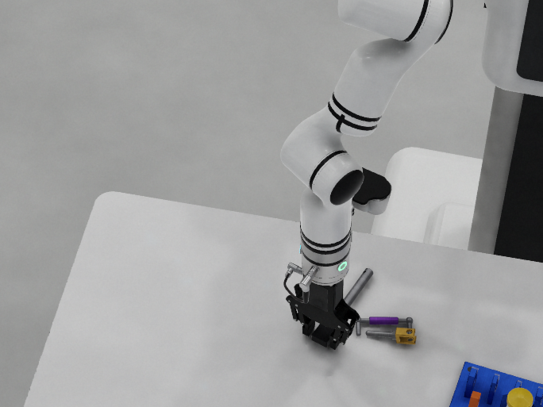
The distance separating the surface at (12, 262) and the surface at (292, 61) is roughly 0.7 meters.
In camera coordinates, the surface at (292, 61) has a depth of 3.5 meters.
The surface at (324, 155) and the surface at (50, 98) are 1.6 meters apart.
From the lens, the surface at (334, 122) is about 1.8 meters away.
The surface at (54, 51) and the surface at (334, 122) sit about 1.8 meters from each other.
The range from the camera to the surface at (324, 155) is 1.9 meters.
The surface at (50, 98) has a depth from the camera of 3.4 meters.
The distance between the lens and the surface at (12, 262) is 3.2 meters.
